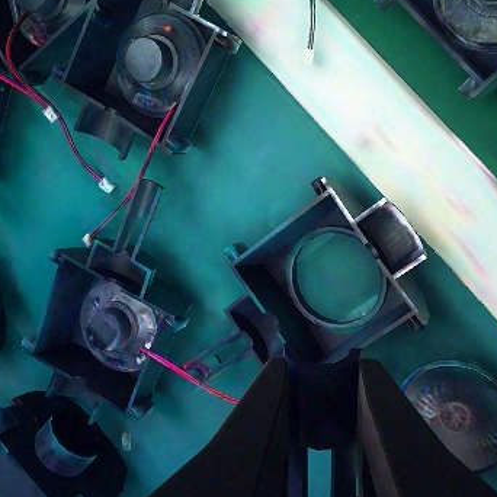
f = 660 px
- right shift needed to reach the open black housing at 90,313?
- no
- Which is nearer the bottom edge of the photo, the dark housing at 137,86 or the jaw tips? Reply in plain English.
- The jaw tips are nearer the bottom of the photo than the dark housing at 137,86.
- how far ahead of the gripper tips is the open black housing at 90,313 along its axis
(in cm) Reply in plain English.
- Still 17.3cm.
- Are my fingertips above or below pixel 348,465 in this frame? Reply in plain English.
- The fingertips appear above pixel 348,465 in the frame.
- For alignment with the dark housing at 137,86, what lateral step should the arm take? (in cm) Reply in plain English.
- For the dark housing at 137,86: 8.3cm left.
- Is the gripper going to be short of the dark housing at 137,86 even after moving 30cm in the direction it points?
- no
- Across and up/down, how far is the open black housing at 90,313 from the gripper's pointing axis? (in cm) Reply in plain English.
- Shift 10.9cm left and 11.6cm down.
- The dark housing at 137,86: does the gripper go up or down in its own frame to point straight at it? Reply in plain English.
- Go down.
